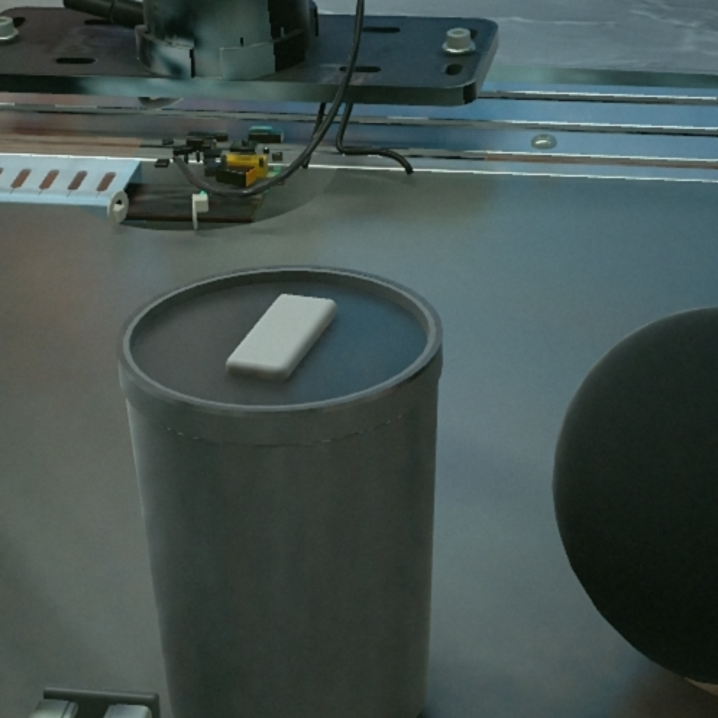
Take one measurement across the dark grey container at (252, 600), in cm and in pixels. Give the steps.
Actual size ≈ 7.3 cm
Edge pixels: (143, 516), (433, 516)
Size in the image = 433 - 143 = 290 px
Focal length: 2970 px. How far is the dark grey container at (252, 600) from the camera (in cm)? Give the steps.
Distance = focal length * actual size / size in the image = 2970 * 7.3 / 290 = 74.8 cm
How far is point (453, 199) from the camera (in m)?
1.075
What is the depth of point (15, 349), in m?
0.986
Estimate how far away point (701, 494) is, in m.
0.718
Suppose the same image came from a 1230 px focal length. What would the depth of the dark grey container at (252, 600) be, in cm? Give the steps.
Distance = focal length * actual size / size in the image = 1230 * 7.3 / 290 = 31.0 cm
